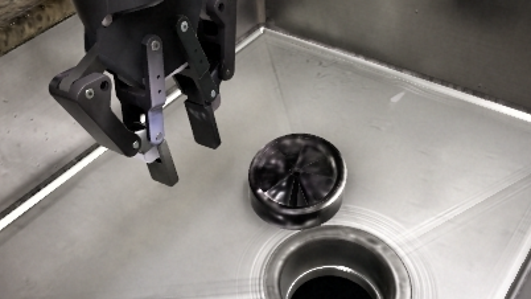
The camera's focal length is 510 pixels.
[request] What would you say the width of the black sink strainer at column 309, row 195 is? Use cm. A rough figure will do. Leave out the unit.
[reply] 8
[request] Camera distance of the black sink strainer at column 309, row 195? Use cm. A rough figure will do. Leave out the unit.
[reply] 44
